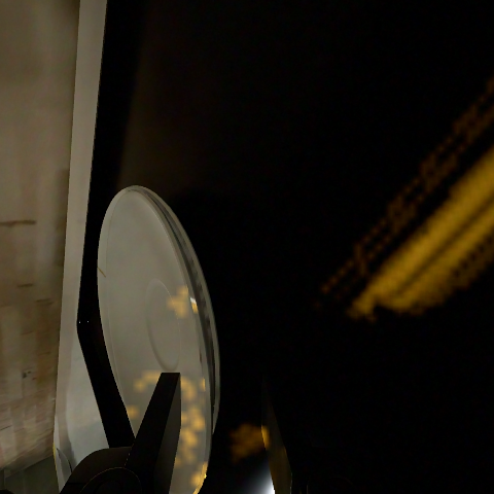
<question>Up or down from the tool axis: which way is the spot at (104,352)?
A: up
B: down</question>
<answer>B</answer>
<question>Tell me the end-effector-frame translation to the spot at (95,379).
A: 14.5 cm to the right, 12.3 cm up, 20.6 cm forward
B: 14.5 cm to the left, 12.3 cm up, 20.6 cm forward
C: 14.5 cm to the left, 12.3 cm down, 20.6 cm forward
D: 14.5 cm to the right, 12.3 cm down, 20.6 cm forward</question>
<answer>C</answer>
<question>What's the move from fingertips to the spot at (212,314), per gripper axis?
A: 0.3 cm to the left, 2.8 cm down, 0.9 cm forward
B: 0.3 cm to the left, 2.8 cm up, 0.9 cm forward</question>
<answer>B</answer>
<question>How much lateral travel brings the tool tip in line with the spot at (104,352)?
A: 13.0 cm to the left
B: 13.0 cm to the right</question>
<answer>A</answer>
